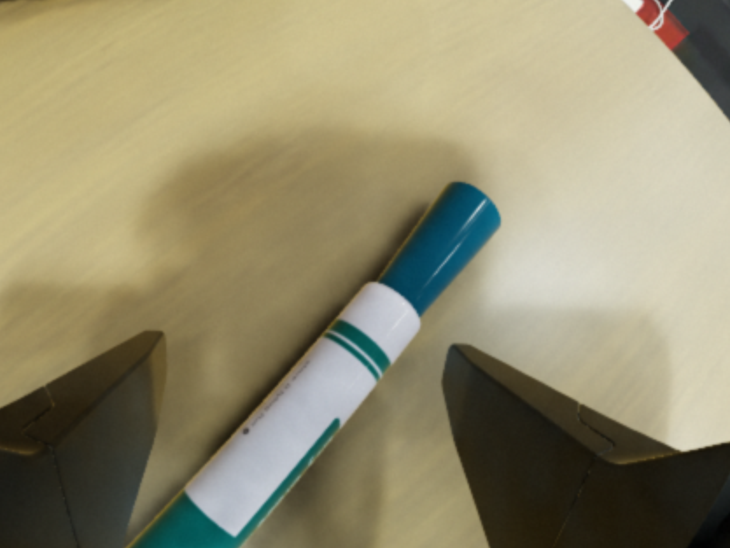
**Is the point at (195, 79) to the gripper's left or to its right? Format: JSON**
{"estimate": "left"}

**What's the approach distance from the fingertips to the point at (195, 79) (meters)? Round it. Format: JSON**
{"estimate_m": 0.07}

